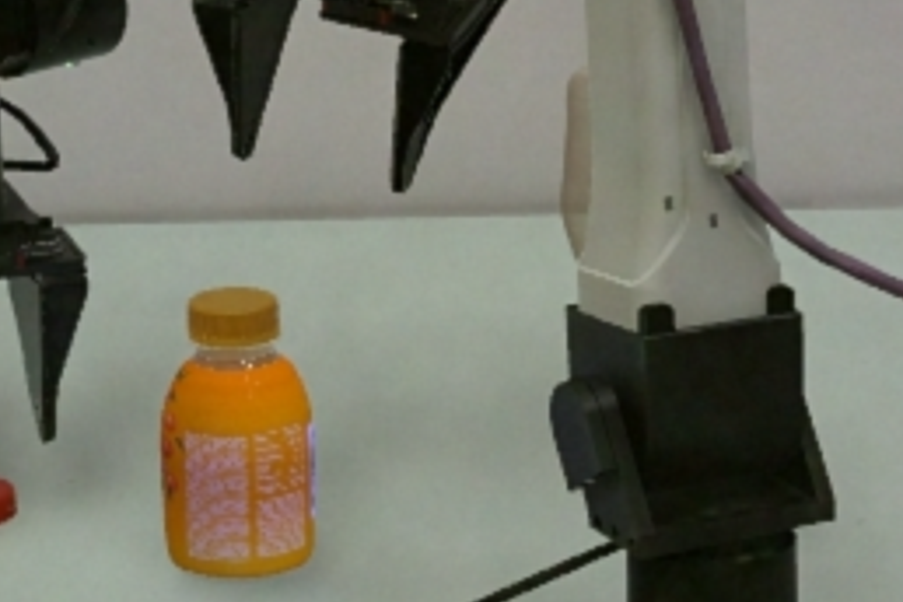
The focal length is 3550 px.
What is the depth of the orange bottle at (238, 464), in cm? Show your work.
Real size ≈ 10.5 cm
Opposite edges: (238, 339), (238, 583)
Size in the image = 583 - 339 = 244 px
Distance from the camera = focal length × real size / size in the image = 3550 × 10.5 / 244 = 152.8 cm
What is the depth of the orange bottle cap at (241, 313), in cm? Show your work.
Real size ≈ 4.0 cm
Opposite edges: (185, 313), (280, 313)
Size in the image = 280 - 185 = 95 px
Distance from the camera = focal length × real size / size in the image = 3550 × 4.0 / 95 = 149.5 cm
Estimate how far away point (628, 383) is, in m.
1.28
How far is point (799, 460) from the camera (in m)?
1.31
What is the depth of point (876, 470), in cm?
163.3
